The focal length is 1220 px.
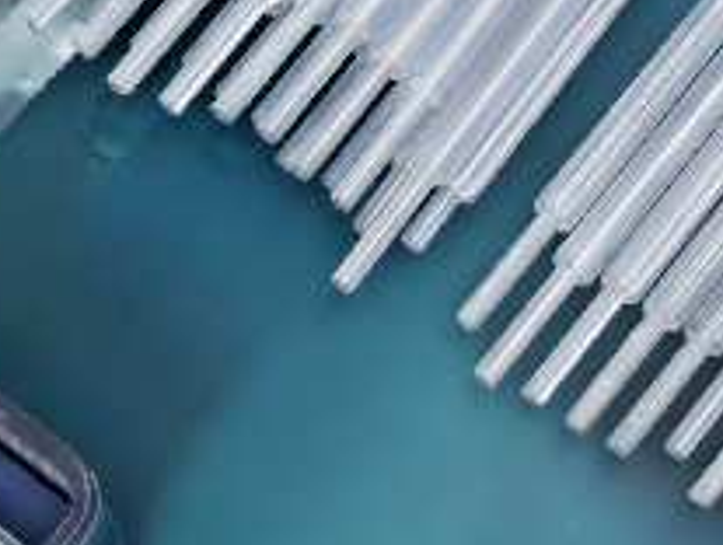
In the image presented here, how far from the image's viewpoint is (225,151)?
1.091 ft

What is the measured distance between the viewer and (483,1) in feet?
1.072

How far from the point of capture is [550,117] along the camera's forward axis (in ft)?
1.122

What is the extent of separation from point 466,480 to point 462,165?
3.22 inches

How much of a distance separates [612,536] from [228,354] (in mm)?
108

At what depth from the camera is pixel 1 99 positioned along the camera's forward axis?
33.2 cm

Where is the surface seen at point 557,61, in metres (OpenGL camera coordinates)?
(0.053, 0.056, -0.334)

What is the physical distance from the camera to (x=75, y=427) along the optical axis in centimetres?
30.4

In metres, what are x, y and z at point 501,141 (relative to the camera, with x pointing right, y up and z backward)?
(0.037, 0.034, -0.326)

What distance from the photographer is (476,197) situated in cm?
32.5

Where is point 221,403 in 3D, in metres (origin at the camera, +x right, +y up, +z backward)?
(-0.035, -0.033, -0.309)

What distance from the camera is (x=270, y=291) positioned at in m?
0.320

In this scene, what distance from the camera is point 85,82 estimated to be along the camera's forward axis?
337 millimetres

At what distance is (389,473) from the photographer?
305 millimetres

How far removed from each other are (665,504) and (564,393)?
3.9 centimetres
